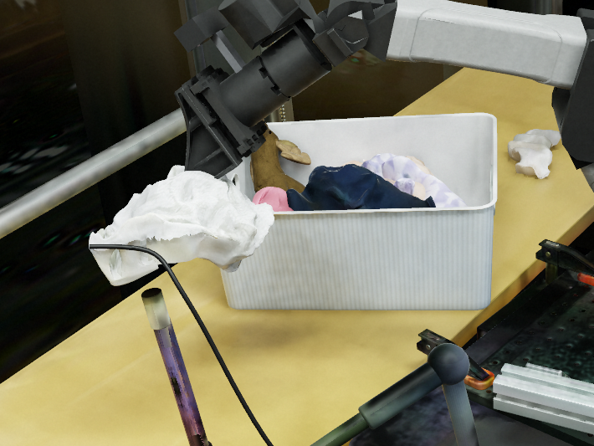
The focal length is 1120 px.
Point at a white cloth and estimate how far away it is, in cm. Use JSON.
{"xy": [166, 215], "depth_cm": 114.4}
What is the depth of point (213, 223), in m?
1.15
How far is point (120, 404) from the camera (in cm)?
143.5
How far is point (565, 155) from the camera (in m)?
1.82
